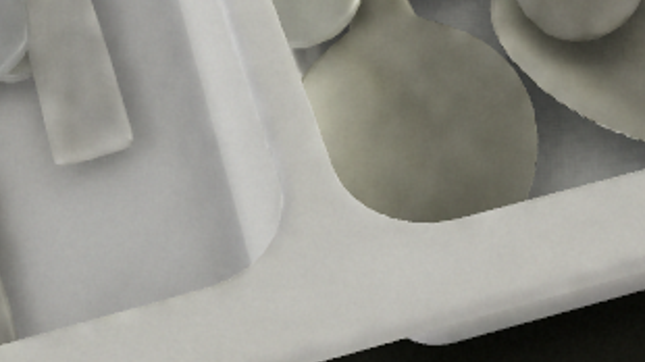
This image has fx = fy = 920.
The 3D distance between the spot at pixel 392,161 and the spot at pixel 44,250 comes to 5.6 cm.
The 3D distance between the spot at pixel 256,234 and the spot at pixel 207,42 comes to 3.1 cm.
The 3D distance between the spot at pixel 231,11 and the spot at pixel 240,7 comes to 0.1 cm.
Measured from the camera, the spot at pixel 475,90 sits behind the spot at pixel 240,7 by 3.9 cm.
The distance from the camera to the spot at pixel 44,250 comes out to 14.1 cm.
Measured from the camera, the spot at pixel 231,11 is 10.8 cm away.
The distance from the camera to the spot at pixel 392,161 is 14.3 cm.
The image puts the spot at pixel 207,42 at a depth of 13.4 cm.
